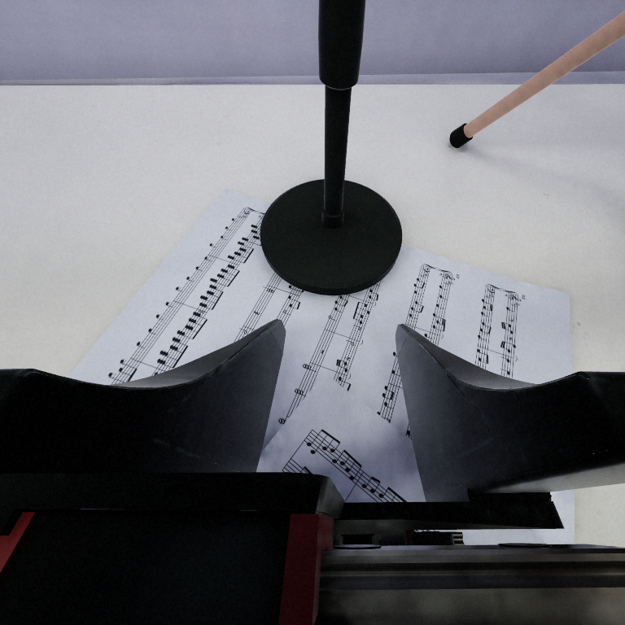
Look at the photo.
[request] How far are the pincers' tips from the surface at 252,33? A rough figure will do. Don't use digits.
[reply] Thirty-seven centimetres.
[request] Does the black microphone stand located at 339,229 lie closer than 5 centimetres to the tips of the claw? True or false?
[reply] False.
